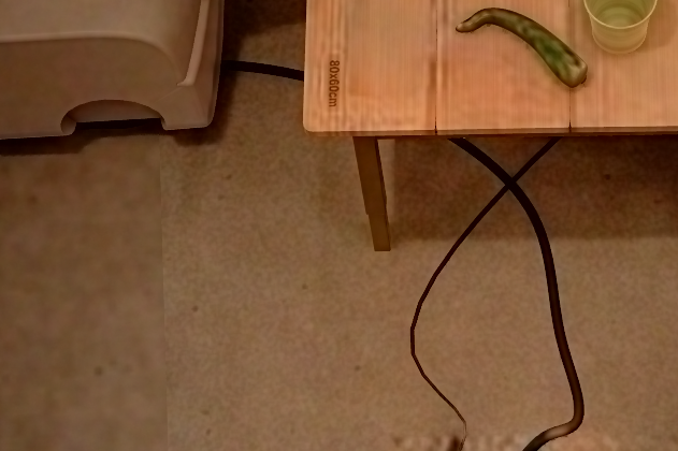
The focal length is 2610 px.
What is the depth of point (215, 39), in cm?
329.0
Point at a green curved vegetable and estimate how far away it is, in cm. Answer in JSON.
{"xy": [511, 20], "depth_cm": 288.2}
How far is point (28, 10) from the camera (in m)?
3.105
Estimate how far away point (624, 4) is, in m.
2.895
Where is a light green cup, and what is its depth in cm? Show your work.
Location: (628, 17)
Edges: (585, 9), (654, 9)
Span in the image = 654 − 585 = 69 px
Physical span ≈ 7.6 cm
Distance from the camera = focal length × physical span ÷ span in the image = 2610 × 7.6 ÷ 69 = 287.5 cm
